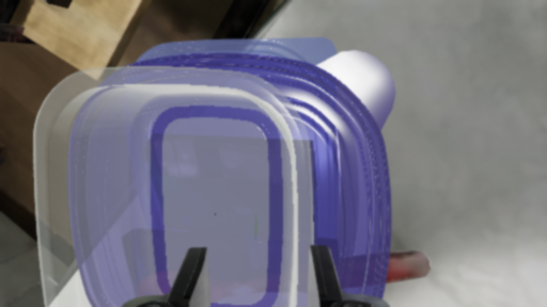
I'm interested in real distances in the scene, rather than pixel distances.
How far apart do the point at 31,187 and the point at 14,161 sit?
3.17 inches

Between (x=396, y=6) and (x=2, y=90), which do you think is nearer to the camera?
(x=396, y=6)

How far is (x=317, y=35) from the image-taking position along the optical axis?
1.027ft

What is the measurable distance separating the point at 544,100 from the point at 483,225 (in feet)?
0.264

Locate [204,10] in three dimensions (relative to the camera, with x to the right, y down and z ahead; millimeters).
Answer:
(-164, -343, 1241)

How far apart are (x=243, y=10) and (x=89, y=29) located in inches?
23.71

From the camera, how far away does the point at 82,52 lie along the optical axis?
53.8 cm

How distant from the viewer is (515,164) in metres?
0.305

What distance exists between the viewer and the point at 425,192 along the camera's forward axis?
0.315m

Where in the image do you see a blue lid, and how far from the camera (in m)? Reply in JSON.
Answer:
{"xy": [294, 51], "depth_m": 0.259}

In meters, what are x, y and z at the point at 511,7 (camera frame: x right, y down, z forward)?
(0.135, -0.083, 0.295)

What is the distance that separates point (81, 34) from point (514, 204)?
1.434 ft

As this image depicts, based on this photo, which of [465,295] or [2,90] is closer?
[465,295]

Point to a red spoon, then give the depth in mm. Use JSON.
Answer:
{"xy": [408, 268], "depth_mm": 261}

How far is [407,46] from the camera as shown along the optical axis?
30.6 cm

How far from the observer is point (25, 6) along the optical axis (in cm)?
53.9

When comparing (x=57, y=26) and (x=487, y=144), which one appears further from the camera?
(x=57, y=26)

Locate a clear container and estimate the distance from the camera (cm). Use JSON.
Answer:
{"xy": [74, 158], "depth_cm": 22.6}

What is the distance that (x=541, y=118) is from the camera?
0.300m

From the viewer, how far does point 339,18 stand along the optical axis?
1.017ft
